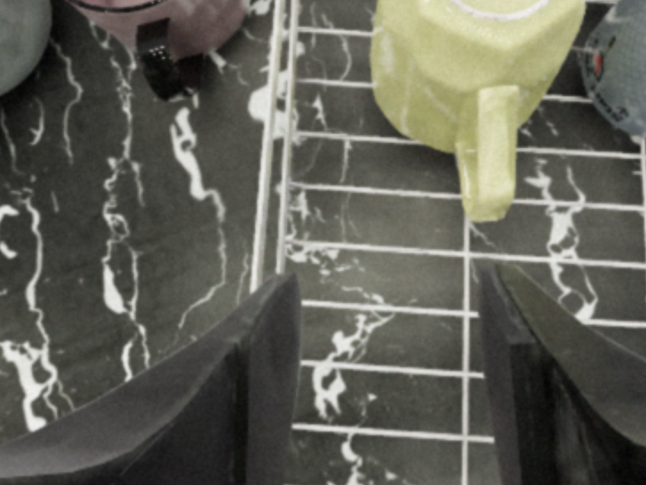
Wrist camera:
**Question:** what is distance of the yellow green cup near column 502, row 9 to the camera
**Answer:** approximately 23.6 cm

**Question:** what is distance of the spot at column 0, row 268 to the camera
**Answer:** approximately 41.9 cm

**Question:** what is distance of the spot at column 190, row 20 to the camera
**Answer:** approximately 35.6 cm

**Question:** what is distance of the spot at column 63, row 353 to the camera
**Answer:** approximately 41.0 cm

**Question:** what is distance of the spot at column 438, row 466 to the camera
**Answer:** approximately 38.0 cm

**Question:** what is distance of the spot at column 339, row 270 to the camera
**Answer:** approximately 39.4 cm

